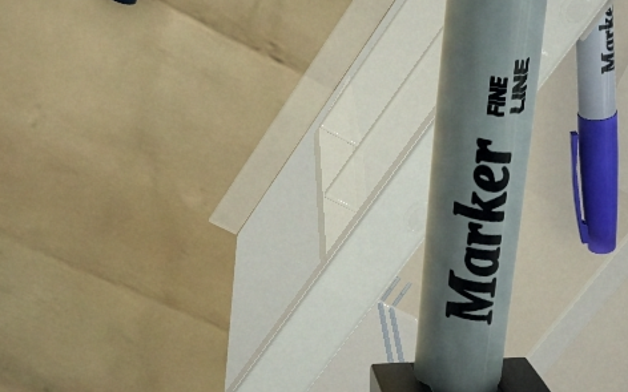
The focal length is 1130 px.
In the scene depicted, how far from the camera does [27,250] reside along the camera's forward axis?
14.13 inches

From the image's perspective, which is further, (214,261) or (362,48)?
(214,261)

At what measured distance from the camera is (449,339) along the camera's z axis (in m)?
0.151

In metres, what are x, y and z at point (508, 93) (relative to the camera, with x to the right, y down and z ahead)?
(0.023, -0.012, 0.132)

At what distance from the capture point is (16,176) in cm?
34.6

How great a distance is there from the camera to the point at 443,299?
14.9 cm

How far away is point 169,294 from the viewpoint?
37.1 centimetres

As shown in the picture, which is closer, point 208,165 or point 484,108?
point 484,108

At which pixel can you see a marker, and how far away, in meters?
[494, 91], 0.132 meters

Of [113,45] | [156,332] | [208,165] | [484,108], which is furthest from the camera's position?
[156,332]

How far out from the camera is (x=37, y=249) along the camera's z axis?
0.359 meters

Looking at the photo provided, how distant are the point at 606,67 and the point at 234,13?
0.108 metres

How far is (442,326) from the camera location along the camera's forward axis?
151mm

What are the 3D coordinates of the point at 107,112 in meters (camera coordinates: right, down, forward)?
(-0.061, -0.025, 0.338)

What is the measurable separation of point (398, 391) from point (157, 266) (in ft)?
0.719

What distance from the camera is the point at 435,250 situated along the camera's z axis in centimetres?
14.6

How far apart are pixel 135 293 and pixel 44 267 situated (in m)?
0.030

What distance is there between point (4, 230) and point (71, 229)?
0.067ft
